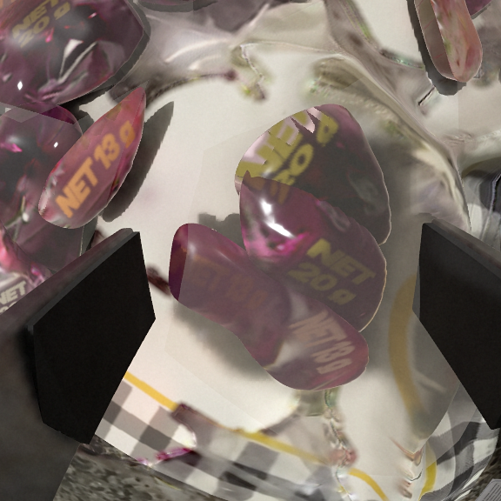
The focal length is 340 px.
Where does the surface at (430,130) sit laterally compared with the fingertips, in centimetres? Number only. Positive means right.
+6.0
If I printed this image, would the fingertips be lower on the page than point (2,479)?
no
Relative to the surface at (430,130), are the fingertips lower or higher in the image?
lower
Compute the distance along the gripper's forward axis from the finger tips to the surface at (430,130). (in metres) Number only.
0.044
